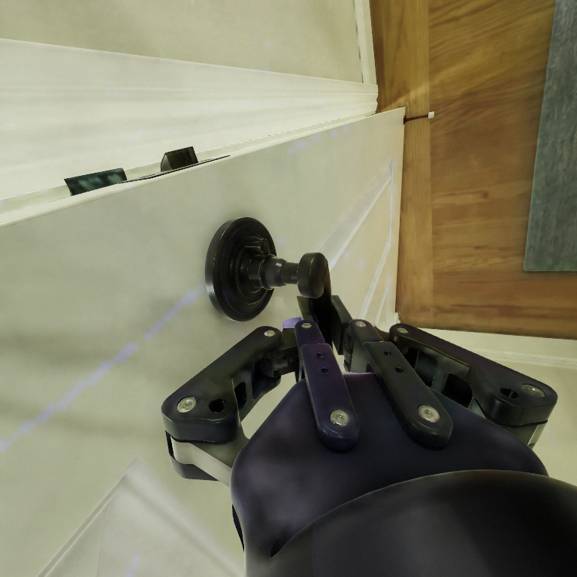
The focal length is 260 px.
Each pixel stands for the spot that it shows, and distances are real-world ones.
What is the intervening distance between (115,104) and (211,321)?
0.514 feet

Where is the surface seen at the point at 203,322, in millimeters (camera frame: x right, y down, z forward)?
(-46, 19, 139)

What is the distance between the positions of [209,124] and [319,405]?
262 mm

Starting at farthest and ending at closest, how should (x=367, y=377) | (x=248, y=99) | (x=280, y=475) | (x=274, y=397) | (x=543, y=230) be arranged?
(x=543, y=230) → (x=248, y=99) → (x=274, y=397) → (x=367, y=377) → (x=280, y=475)

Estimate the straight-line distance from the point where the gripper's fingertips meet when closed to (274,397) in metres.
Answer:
0.098

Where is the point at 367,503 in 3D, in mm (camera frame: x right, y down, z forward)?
(12, 32, 38)

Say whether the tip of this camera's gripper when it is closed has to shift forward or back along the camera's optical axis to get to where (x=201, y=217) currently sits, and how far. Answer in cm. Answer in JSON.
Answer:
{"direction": "back", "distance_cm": 4.1}

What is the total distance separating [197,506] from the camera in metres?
0.149

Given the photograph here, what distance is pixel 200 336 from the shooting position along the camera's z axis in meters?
0.137

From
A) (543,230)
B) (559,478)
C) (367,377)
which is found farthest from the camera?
(543,230)

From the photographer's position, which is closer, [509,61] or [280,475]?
[280,475]

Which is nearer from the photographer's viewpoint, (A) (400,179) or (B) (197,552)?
(B) (197,552)

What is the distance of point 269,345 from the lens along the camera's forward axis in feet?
0.359

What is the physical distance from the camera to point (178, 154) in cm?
12.9

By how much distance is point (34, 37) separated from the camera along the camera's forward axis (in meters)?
0.142

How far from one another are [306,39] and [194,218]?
473mm

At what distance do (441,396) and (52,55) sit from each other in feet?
0.811

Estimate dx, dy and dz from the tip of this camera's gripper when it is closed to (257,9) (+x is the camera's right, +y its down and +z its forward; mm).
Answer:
(-56, -350, 136)

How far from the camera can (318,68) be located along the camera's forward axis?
455mm

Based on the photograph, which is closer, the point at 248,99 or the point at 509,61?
the point at 248,99

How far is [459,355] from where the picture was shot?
10.3 cm

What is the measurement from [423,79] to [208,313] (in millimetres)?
957

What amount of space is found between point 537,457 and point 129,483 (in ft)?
0.502

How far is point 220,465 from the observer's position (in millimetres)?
72

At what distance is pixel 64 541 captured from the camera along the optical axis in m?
0.091

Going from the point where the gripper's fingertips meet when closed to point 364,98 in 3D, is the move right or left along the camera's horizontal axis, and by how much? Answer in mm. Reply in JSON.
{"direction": "right", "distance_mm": 181}

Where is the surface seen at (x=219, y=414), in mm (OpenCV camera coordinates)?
(-20, 37, 75)
